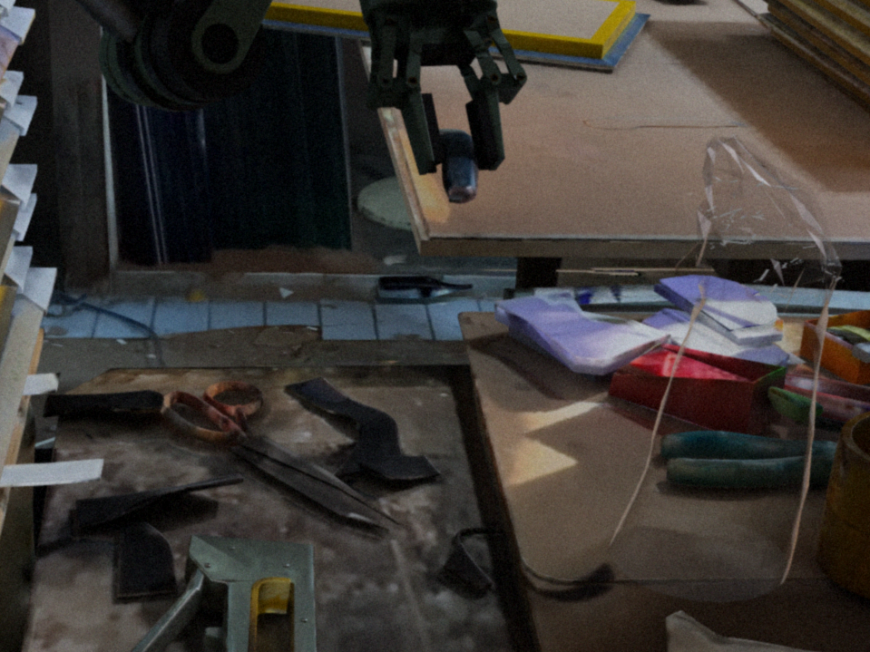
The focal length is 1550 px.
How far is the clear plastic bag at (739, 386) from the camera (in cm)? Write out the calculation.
Real size ~ 23.6 cm
Edges: (689, 600), (789, 175)
Size in pixels = sqrt((789 - 689)**2 + (600 - 175)**2) = 437 px
Distance = focal length * real size / size in pixels = 1550 * 23.6 / 437 = 83.7 cm
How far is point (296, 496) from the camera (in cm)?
94.7
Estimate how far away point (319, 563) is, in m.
0.882
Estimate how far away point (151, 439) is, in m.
1.002
